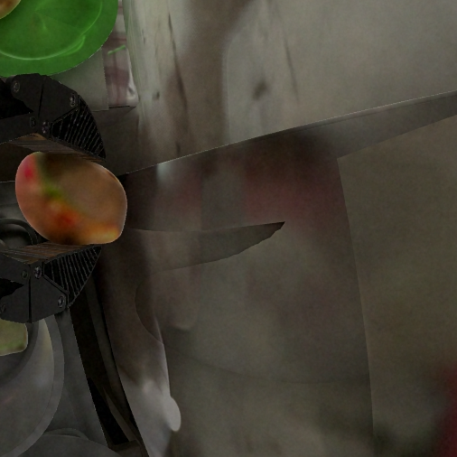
how much further does the gripper need to advance to be level with the rounded oval produce at 0,3
[millimeters]

89 mm

is the rounded oval produce at 0,3 more right than the gripper fingers

no

